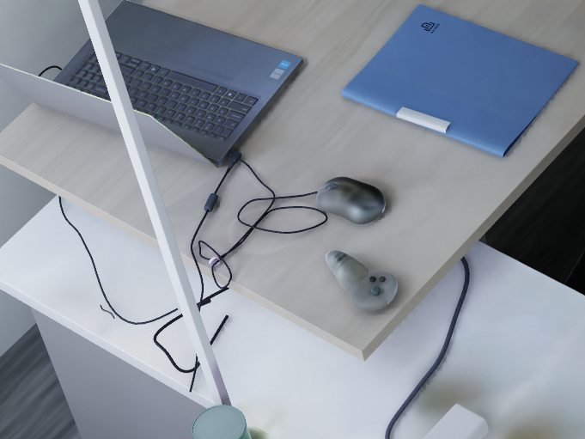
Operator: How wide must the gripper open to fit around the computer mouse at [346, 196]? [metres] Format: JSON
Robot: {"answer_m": 0.06}
